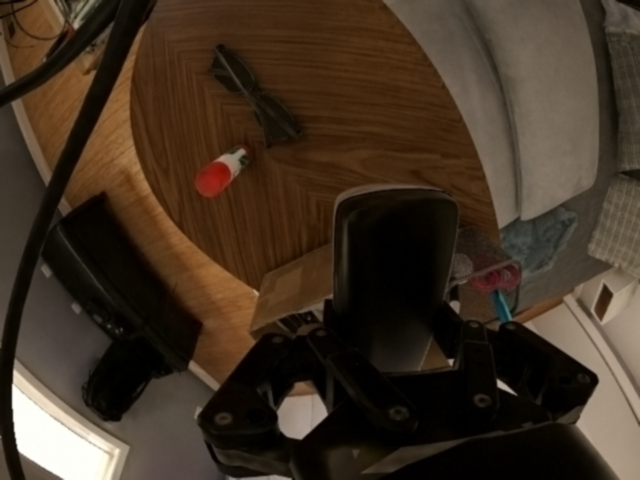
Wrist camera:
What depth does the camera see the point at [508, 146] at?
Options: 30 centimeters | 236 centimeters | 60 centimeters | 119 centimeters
60 centimeters
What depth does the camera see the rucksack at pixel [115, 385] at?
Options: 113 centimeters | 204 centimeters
113 centimeters
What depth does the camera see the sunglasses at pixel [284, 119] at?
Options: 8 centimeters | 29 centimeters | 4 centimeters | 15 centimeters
29 centimeters
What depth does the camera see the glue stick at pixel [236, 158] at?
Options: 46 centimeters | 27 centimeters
27 centimeters
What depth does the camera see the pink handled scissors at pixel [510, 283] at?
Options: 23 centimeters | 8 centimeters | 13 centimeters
23 centimeters
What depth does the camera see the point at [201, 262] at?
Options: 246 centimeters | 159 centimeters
159 centimeters
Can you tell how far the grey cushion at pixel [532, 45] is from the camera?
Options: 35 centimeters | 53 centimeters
35 centimeters
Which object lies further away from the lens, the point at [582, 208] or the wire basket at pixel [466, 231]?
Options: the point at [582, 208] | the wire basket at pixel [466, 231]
the point at [582, 208]
